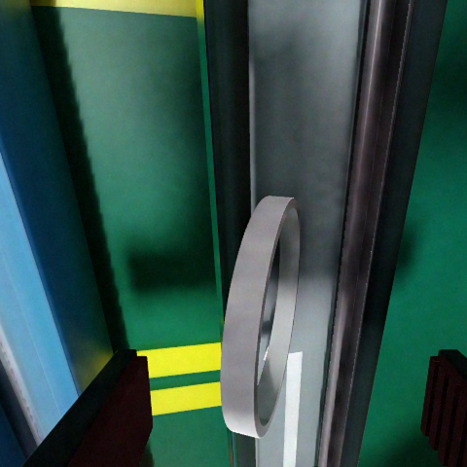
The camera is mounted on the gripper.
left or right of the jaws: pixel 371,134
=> right
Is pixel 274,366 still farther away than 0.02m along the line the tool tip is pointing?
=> yes
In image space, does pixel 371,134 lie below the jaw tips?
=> no
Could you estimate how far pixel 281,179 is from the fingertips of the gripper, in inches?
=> 3.3in
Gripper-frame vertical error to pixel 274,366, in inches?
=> down by 1.3in
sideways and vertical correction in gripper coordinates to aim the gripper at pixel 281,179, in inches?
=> right by 0.1in / up by 1.9in
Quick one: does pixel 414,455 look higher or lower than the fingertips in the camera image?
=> lower
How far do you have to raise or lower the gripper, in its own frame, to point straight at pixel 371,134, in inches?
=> up by 2.6in
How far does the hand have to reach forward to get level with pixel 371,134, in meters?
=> 0.052m
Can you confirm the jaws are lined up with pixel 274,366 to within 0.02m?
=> no
